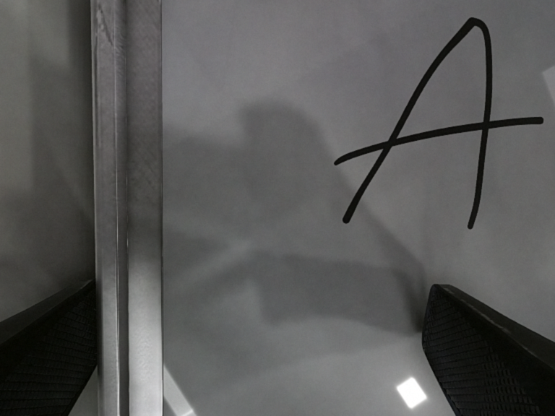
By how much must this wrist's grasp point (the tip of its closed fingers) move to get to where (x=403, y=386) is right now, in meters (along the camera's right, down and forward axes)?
(0.045, 0.030, 0.008)

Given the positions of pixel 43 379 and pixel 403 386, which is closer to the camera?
pixel 43 379

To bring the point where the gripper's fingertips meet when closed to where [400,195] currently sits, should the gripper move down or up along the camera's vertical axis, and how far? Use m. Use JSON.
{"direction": "up", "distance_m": 0.034}

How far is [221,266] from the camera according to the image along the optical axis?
0.369ft

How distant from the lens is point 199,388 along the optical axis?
11.4 cm

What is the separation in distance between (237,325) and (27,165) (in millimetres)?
80

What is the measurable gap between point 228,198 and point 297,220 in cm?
2.2

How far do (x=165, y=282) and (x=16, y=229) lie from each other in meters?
0.049

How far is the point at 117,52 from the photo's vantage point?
0.099 metres

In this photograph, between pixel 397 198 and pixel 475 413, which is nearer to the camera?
pixel 475 413

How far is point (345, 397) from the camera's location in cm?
12.4

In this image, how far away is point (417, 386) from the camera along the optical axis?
0.128 metres

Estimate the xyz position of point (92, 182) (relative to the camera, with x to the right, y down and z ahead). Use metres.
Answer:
(-0.058, -0.008, 0.117)

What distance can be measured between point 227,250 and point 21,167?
0.221 feet

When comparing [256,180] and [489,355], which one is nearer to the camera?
[489,355]

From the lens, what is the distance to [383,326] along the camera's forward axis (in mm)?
124

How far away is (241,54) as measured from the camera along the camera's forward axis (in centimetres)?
10.9

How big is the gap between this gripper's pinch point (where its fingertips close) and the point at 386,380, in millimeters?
48

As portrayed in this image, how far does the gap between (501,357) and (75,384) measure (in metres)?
0.108

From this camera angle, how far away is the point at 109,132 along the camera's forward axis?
100 millimetres

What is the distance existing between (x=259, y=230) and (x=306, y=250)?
0.016m

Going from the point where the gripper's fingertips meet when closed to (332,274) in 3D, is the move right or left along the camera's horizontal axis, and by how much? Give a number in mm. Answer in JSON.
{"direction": "right", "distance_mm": 20}

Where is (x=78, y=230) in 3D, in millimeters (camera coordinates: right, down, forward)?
(-63, 7, 117)

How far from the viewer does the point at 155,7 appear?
0.338 feet

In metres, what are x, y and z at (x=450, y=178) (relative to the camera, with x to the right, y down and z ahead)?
(0.058, -0.010, 0.125)
